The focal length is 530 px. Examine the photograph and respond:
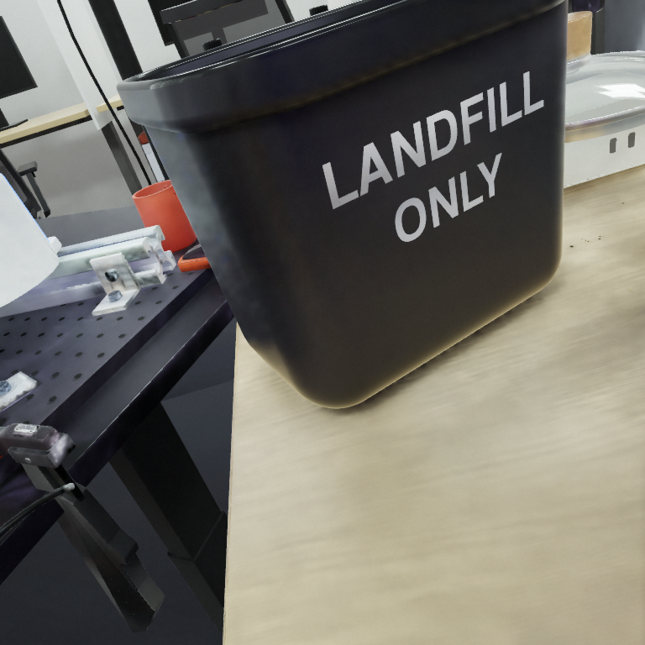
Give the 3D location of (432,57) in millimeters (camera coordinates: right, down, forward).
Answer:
(40, -96, 194)

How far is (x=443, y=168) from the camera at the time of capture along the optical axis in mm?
217

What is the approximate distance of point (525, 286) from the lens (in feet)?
0.899

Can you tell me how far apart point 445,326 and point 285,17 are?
2038 mm

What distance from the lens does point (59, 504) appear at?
1.053ft

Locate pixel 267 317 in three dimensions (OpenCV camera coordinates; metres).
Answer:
(-0.023, -0.002, 0.227)

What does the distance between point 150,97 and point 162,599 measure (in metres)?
0.340

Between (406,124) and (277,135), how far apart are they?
0.172ft

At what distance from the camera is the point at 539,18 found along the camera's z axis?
212mm

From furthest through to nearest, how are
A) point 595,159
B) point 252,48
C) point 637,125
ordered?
point 595,159, point 637,125, point 252,48

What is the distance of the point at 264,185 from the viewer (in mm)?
186

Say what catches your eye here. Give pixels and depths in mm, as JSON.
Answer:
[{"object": "black bin", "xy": [324, 238], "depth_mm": 201}]

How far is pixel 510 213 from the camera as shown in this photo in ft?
0.810

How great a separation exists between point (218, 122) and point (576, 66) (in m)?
0.301

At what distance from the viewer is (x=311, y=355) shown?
0.229 m

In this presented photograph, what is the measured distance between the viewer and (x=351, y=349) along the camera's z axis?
0.753 feet

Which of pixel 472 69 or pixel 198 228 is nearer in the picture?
pixel 472 69

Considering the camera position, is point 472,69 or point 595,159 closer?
point 472,69
